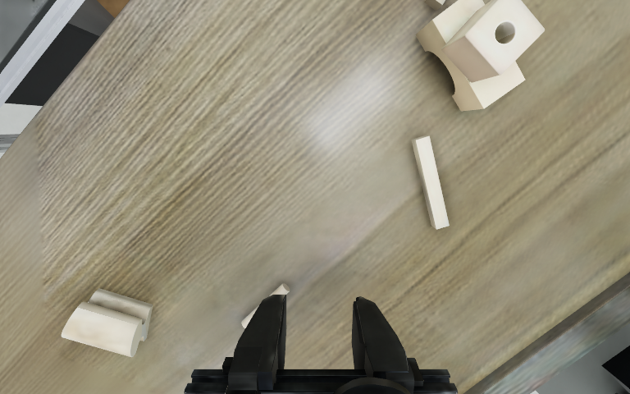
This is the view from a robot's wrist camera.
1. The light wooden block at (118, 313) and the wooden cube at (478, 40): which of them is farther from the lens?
light wooden block
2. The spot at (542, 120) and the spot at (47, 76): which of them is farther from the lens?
spot at (47, 76)
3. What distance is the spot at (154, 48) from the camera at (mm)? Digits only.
210
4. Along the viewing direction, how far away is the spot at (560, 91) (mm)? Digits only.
220
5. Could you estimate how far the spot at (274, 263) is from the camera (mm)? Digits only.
246
